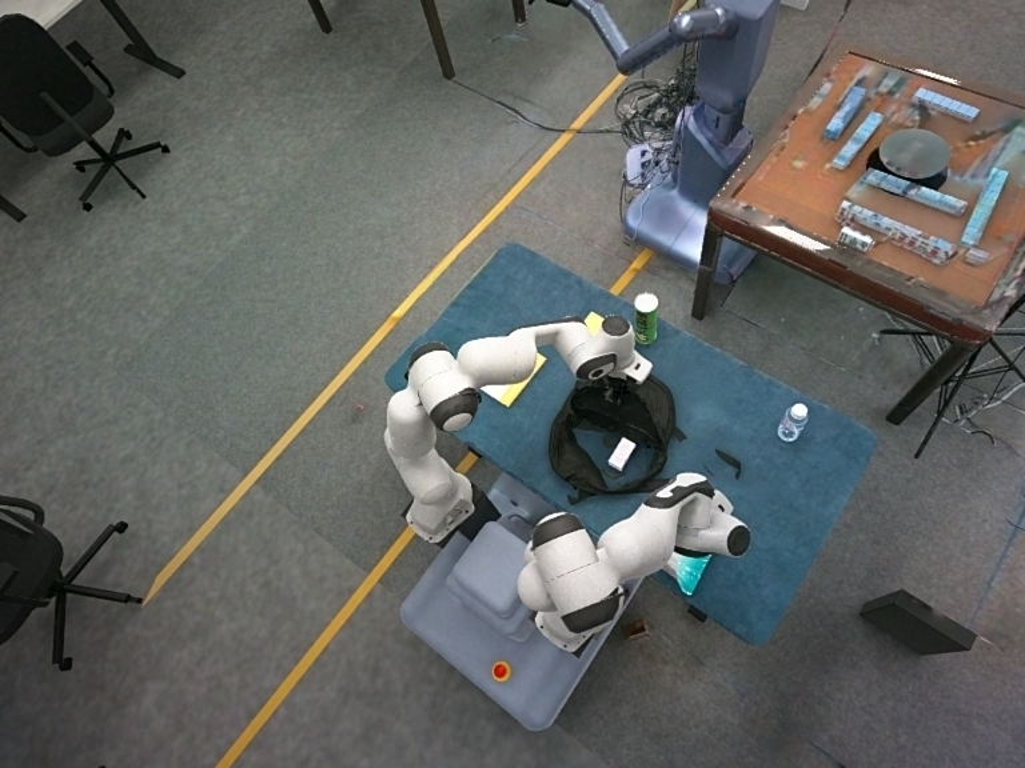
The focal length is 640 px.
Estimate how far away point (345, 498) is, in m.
2.877
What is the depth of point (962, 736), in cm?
214.3
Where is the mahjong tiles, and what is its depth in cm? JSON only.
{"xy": [936, 246], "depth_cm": 203.9}
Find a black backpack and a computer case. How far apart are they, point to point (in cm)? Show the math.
Black backpack: at (659, 418), depth: about 195.1 cm
Computer case: at (908, 612), depth: about 201.4 cm
Difference in the image plane: about 100.6 cm
Depth difference = 201.4 - 195.1 = 6.3 cm
Straight-line distance = sqrt(difference in the image plane^2 + depth difference^2) = sqrt(100.6^2 + 6.3^2) = 100.8 cm
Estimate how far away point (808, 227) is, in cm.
219.0
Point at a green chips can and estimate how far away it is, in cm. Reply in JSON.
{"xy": [646, 304], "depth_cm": 193.5}
